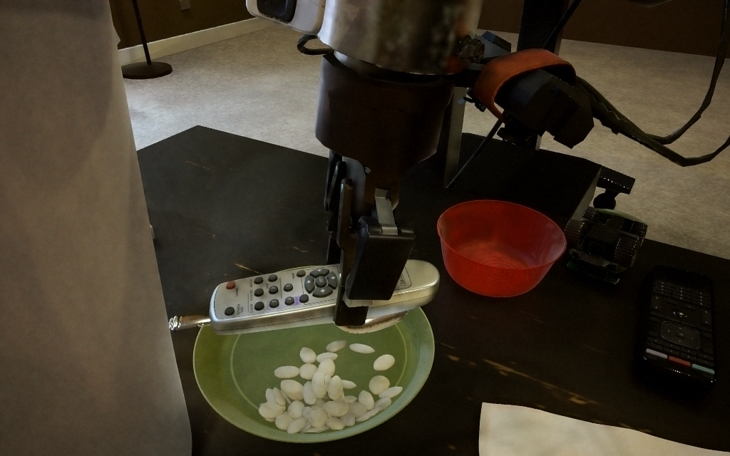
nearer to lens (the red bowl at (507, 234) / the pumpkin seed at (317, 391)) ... The pumpkin seed
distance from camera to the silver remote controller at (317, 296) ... 34.9 cm
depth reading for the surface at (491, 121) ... 199.3 cm
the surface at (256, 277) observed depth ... 37.3 cm
